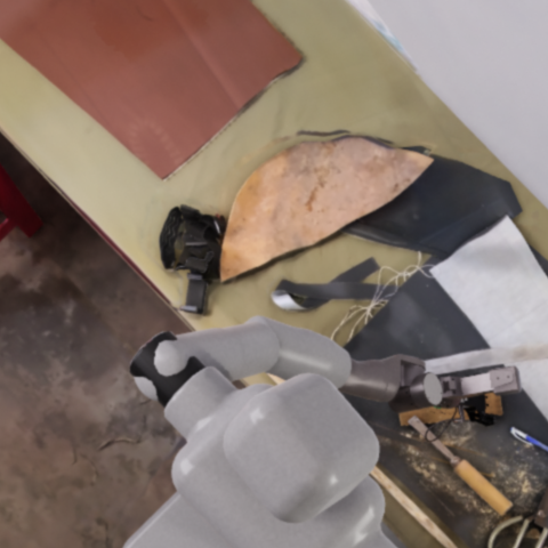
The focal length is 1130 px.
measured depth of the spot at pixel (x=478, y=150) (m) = 2.38
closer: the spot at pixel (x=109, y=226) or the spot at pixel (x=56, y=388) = spot at pixel (x=109, y=226)
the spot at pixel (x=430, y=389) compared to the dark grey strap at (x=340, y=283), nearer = spot at pixel (x=430, y=389)
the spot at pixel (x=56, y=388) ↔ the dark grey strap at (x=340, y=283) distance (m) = 0.86
